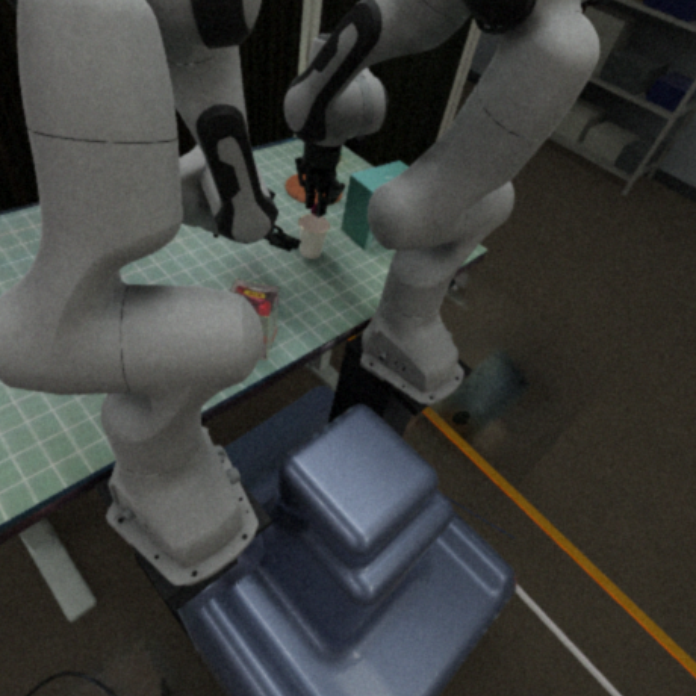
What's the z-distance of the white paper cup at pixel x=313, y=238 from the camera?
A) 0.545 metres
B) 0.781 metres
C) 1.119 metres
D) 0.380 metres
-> C
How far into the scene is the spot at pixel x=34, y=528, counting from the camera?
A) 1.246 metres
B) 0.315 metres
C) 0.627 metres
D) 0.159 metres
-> A
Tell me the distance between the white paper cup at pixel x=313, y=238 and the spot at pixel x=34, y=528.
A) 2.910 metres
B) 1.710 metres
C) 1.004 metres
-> C
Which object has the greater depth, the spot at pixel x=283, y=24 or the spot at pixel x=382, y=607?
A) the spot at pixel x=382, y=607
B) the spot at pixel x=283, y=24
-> B
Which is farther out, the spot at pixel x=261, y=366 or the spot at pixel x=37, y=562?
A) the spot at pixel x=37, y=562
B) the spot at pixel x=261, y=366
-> A
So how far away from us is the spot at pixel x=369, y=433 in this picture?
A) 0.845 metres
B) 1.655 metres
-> A
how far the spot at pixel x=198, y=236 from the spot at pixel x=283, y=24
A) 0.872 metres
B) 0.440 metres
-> A
